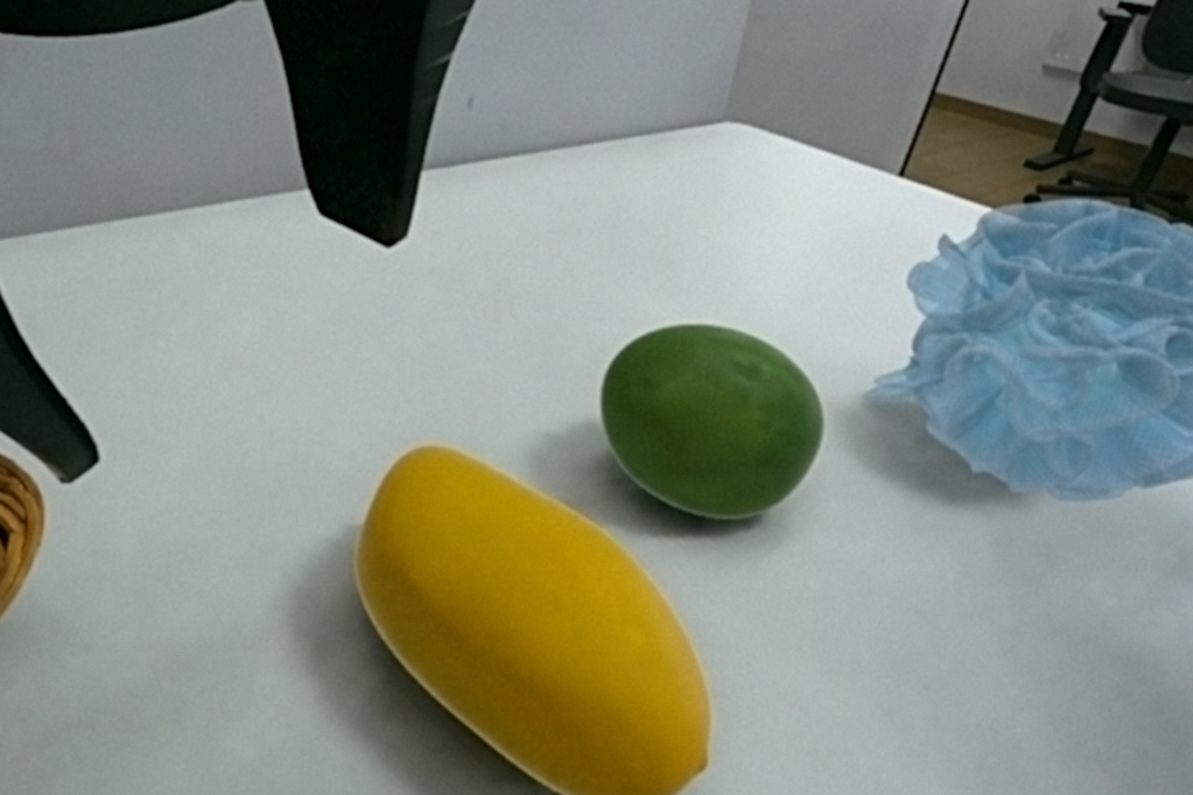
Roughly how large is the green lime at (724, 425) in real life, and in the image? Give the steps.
True size ≈ 8.0 cm
Opposite edges: (607, 367), (810, 468)
Size in the image = √((810 - 607)² + (468 - 367)²) = 227 px
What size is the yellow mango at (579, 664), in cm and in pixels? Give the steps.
True size ≈ 10.7 cm
Opposite edges: (375, 494), (705, 769)
Size in the image = √((705 - 375)² + (769 - 494)²) = 430 px
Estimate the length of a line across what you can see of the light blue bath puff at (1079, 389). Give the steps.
True size ≈ 11.1 cm
Opposite edges: (1042, 490), (1146, 212)
Size in the image = √((1146 - 1042)² + (490 - 212)²) = 297 px
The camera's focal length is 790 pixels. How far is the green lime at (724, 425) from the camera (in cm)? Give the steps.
Distance from the camera = focal length × true size / size in the image = 790 × 8.0 / 227 = 27.8 cm
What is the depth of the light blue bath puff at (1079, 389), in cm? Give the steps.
Distance from the camera = focal length × true size / size in the image = 790 × 11.1 / 297 = 29.5 cm
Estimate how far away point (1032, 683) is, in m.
0.244
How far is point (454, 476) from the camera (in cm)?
22.8
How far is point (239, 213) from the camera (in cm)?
50.4
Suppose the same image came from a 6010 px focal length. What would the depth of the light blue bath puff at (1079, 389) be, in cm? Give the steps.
Distance from the camera = focal length × true size / size in the image = 6010 × 11.1 / 297 = 224.6 cm
